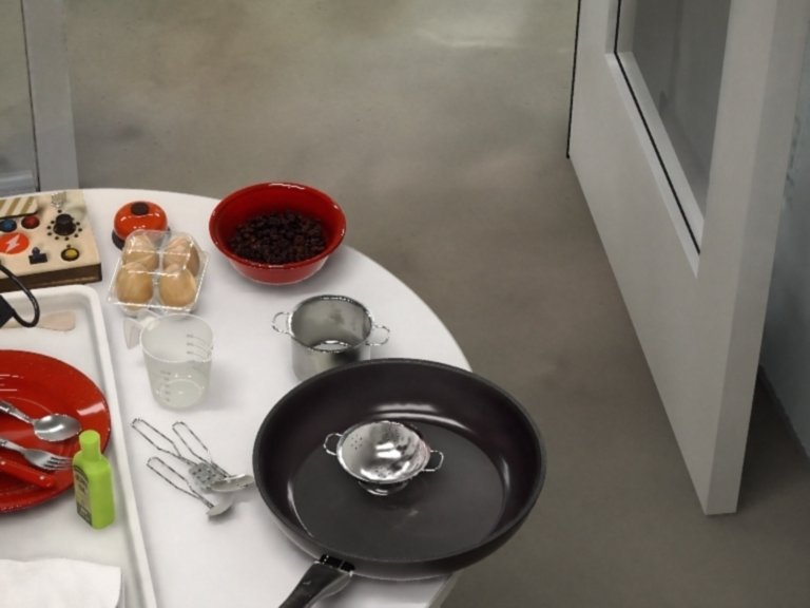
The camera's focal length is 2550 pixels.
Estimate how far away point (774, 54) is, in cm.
322.1
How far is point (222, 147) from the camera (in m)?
4.44
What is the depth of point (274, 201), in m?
3.08
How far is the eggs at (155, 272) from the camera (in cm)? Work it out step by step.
Real size ≈ 10.3 cm
Opposite edges: (117, 262), (202, 286)
Size in pixels = √((202 − 117)² + (286 − 262)²) = 88 px
Depth = focal length × real size / size in pixels = 2550 × 10.3 / 88 = 298.5 cm
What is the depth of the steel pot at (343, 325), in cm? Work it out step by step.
Real size ≈ 9.9 cm
Opposite edges: (291, 344), (374, 317)
Size in pixels = √((374 − 291)² + (344 − 317)²) = 87 px
Depth = focal length × real size / size in pixels = 2550 × 9.9 / 87 = 290.2 cm
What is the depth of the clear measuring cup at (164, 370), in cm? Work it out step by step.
Real size ≈ 10.2 cm
Opposite edges: (161, 404), (171, 313)
Size in pixels = √((171 − 161)² + (404 − 313)²) = 92 px
Depth = focal length × real size / size in pixels = 2550 × 10.2 / 92 = 282.7 cm
